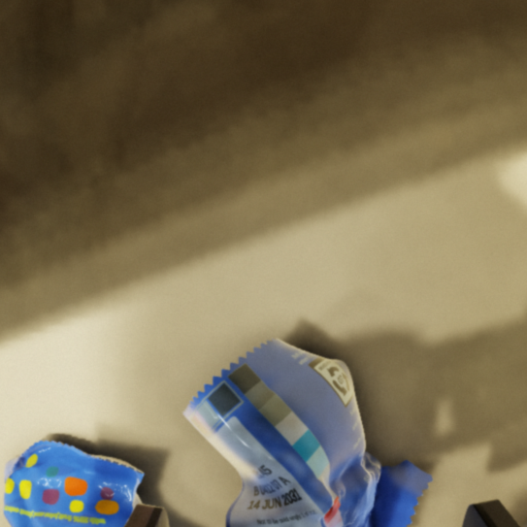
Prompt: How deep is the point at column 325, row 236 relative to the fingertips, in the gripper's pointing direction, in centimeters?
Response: Roughly 2.3 centimeters ahead of the tips.

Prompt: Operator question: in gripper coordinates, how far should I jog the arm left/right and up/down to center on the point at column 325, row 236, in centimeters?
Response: Shift 0.2 centimeters to the right and 7.4 centimeters up.

